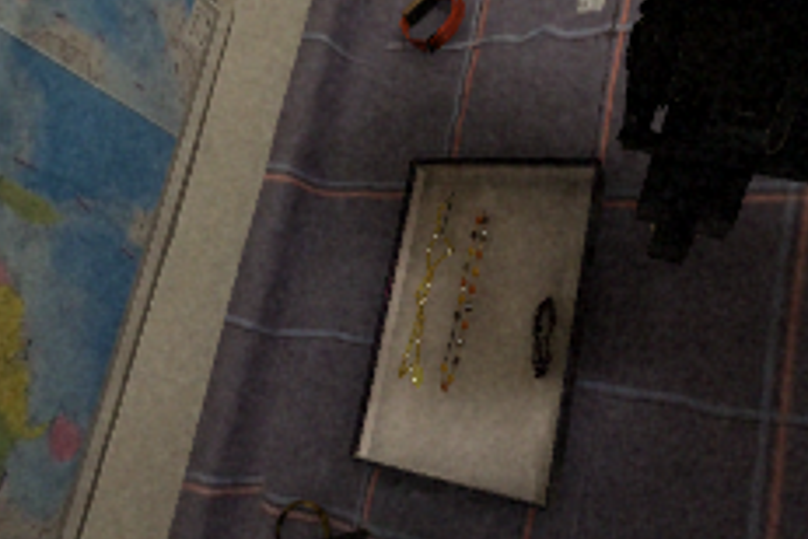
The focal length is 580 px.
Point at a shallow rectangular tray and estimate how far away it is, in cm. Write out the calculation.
Position in the image: (463, 442)
Edges: (452, 486), (502, 158)
Size in the image = √((502 − 452)² + (486 − 158)²) = 332 px
Real size ≈ 31.9 cm
Depth = focal length × real size / size in the image = 580 × 31.9 / 332 = 55.7 cm
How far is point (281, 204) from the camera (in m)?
0.65
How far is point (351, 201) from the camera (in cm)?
65.3
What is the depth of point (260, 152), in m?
0.66
